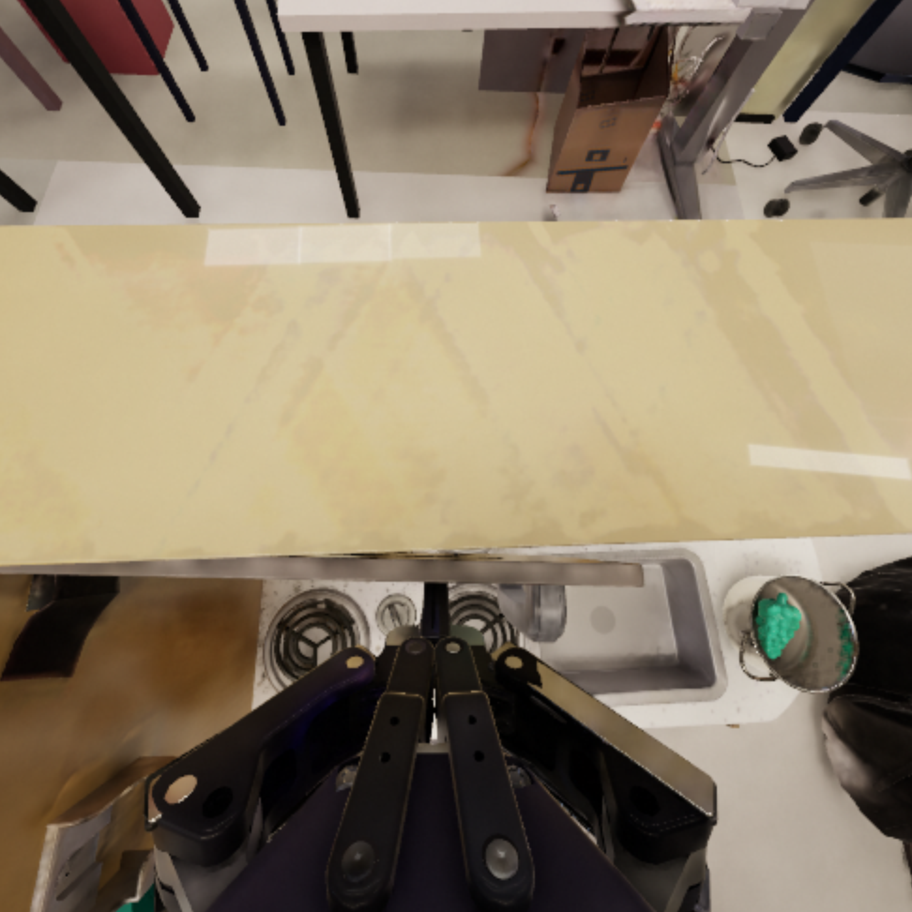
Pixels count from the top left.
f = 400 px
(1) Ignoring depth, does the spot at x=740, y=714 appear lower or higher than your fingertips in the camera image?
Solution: lower
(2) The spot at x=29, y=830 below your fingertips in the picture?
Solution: yes
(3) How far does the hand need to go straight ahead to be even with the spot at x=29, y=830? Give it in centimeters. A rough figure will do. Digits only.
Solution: 2
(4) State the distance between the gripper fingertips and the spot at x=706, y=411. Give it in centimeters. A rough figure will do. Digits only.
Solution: 14
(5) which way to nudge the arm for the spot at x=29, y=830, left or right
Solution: left
